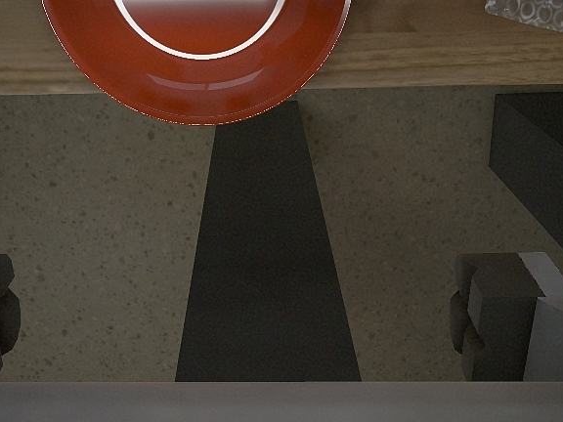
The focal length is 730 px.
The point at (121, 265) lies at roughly one hundred forty-three centimetres from the camera.
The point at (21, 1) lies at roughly thirty-nine centimetres from the camera.
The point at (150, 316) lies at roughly one hundred forty-eight centimetres from the camera.
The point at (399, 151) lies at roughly one hundred thirty-six centimetres from the camera.
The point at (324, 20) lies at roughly thirty-nine centimetres from the camera.
